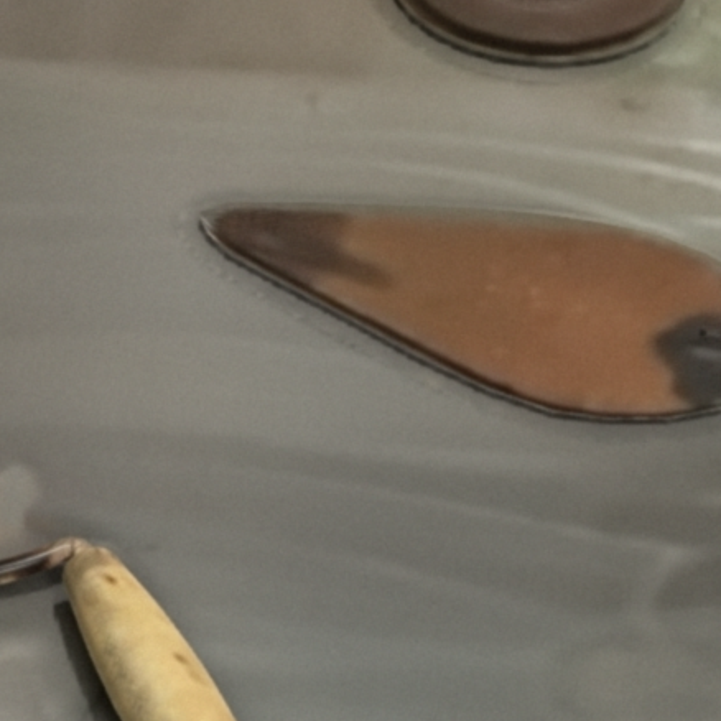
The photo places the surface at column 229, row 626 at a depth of 1.43 m.
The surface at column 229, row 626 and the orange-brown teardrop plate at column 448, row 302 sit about 0.21 m from each other.
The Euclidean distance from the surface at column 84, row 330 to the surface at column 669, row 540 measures 0.25 m.
